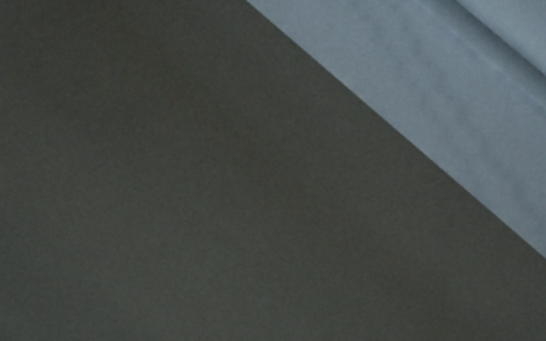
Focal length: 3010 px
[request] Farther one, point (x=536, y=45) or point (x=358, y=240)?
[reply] point (x=358, y=240)
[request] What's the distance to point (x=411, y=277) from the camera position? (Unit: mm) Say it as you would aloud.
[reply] seven hundred seventy-nine millimetres
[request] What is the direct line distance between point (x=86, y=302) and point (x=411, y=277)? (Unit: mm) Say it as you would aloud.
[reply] eighty-four millimetres
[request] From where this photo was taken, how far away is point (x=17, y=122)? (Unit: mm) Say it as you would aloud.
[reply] seven hundred ninety-seven millimetres
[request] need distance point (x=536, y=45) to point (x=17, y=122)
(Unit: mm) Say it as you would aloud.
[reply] two hundred twenty-five millimetres
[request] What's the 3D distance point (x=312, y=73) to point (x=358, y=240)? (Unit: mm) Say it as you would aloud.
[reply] fifty-one millimetres
